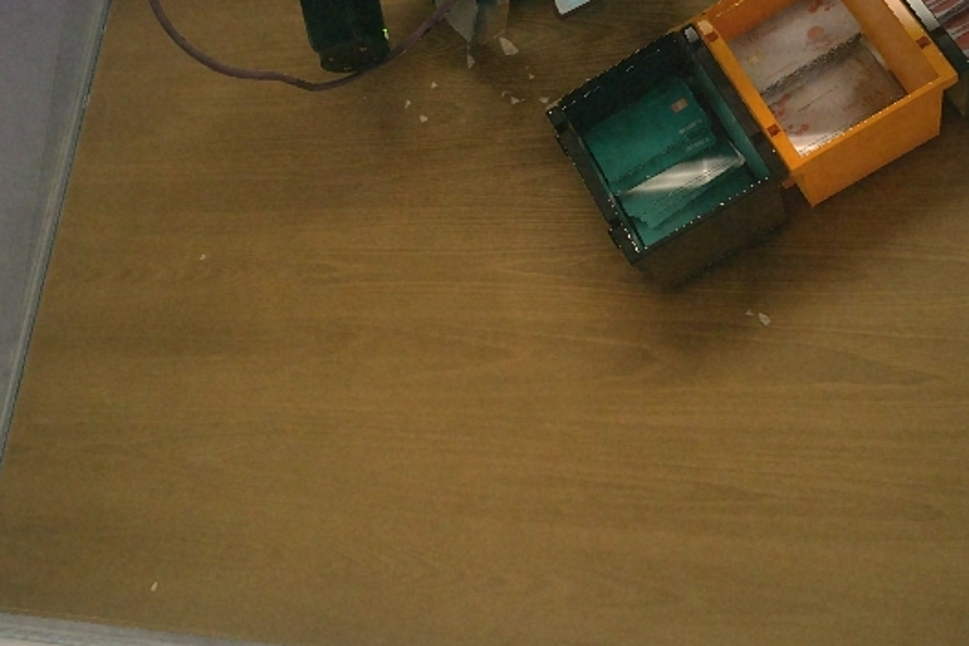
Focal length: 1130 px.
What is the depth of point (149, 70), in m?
1.050
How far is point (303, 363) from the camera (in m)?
0.908
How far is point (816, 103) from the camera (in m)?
0.824
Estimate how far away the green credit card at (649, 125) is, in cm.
83.5
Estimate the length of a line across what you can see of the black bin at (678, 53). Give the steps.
Real size ~ 12.1 cm
Edges: (597, 206), (750, 112)
Size in the image = sqrt((750 - 597)**2 + (206 - 112)**2) = 180 px
